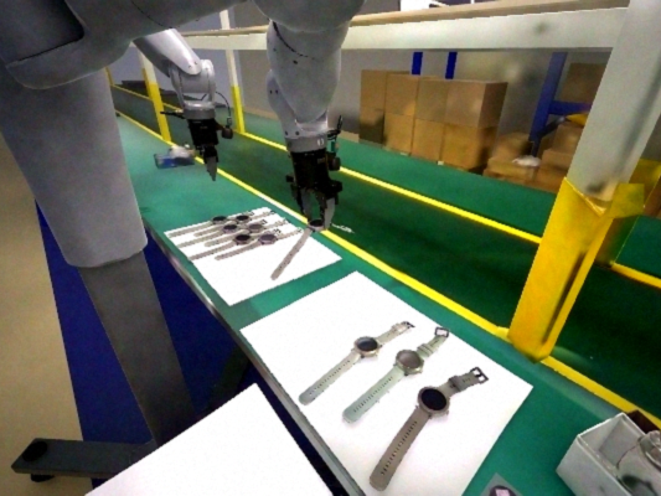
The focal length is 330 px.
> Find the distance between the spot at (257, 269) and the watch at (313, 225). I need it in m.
0.213
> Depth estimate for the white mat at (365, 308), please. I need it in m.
0.686
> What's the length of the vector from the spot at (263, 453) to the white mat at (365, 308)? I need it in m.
0.309
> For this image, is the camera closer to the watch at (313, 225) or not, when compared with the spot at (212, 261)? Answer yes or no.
yes
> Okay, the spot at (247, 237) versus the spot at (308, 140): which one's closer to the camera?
spot at (308, 140)
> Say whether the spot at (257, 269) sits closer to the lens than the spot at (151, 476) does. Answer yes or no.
no
